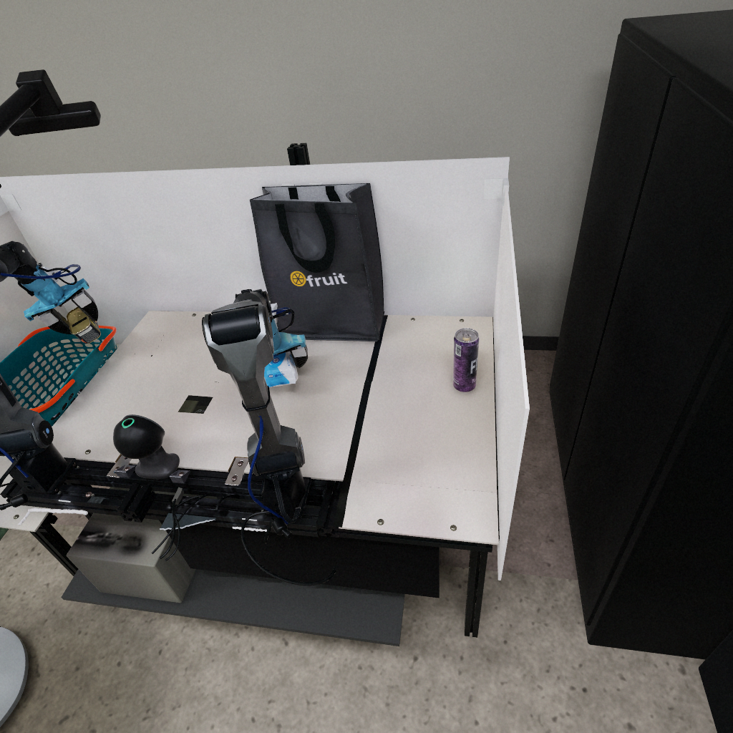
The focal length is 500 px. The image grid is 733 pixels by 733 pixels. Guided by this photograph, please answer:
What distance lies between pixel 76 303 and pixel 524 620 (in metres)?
1.585

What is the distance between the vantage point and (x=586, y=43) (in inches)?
66.16

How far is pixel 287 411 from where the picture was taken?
1228mm

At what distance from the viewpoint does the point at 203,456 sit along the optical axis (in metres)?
1.146

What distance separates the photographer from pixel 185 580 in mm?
1322

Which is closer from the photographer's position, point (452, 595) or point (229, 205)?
point (229, 205)

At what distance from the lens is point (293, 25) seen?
5.852 feet

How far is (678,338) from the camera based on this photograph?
3.023 feet

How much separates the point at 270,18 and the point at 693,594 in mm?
2188

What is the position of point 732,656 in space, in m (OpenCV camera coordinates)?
(0.911, 0.722, 1.252)

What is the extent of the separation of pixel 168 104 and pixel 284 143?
48.8 centimetres

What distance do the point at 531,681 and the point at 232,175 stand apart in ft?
5.320

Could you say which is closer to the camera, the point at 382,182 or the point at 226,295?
the point at 382,182

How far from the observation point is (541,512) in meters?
1.844

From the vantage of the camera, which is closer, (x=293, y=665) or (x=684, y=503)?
(x=684, y=503)

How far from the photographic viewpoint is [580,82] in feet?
5.763

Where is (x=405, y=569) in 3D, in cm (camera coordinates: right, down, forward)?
(8.4, 43.9, 108.8)
